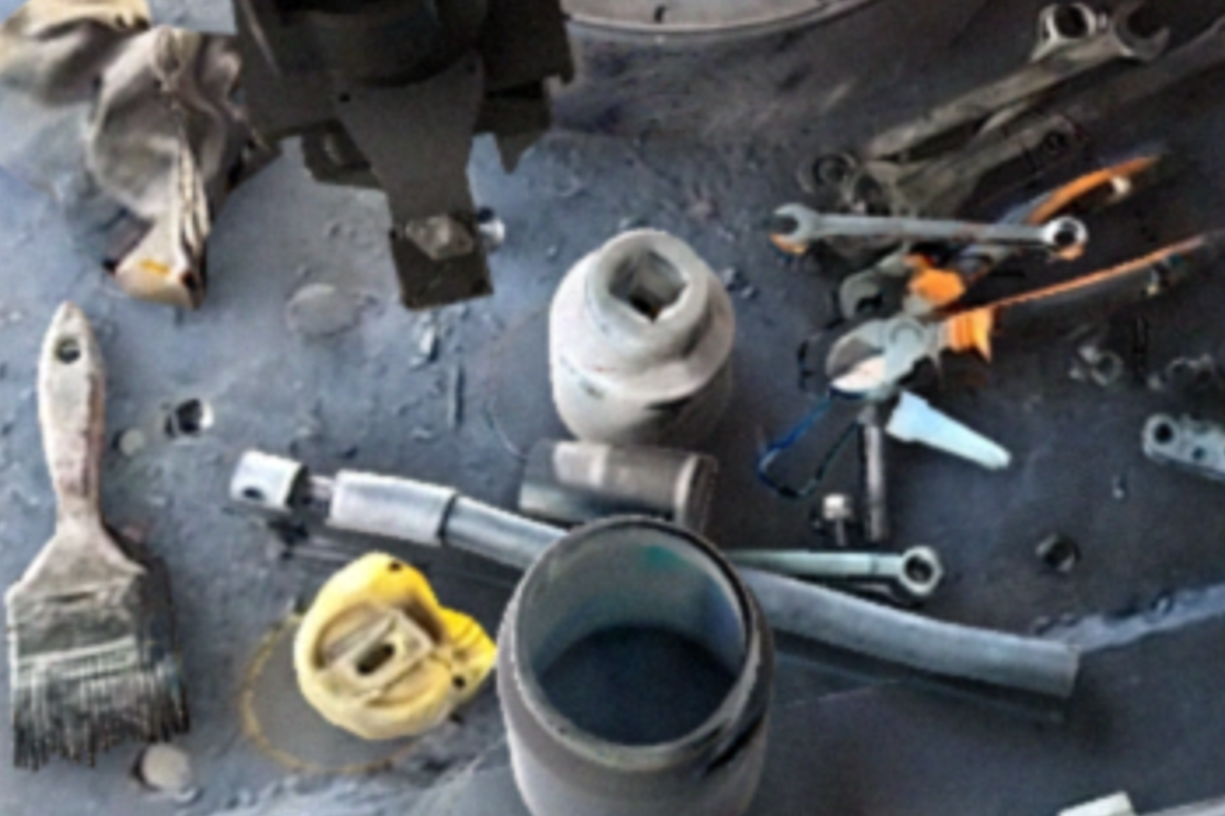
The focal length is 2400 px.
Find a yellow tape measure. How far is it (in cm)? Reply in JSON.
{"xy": [400, 642], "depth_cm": 78.1}
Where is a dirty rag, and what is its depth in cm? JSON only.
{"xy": [176, 141], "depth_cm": 86.5}
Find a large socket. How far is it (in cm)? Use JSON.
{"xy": [638, 348], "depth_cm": 79.9}
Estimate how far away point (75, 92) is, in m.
0.883
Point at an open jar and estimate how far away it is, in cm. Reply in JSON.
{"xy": [635, 653], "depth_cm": 81.1}
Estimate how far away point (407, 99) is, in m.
0.736
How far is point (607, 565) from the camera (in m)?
0.761
